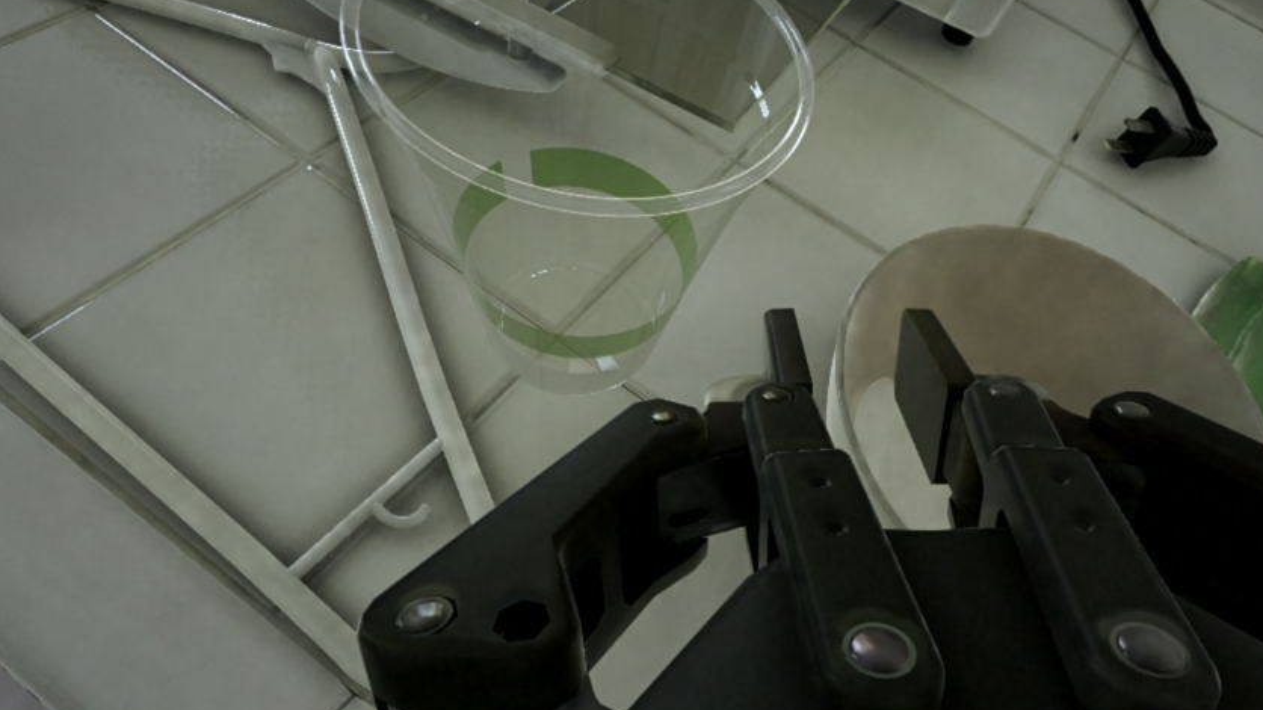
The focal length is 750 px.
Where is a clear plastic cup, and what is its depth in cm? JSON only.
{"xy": [538, 67], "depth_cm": 20.6}
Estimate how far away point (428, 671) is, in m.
0.07
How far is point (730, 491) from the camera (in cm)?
12.1
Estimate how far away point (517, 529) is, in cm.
9.3
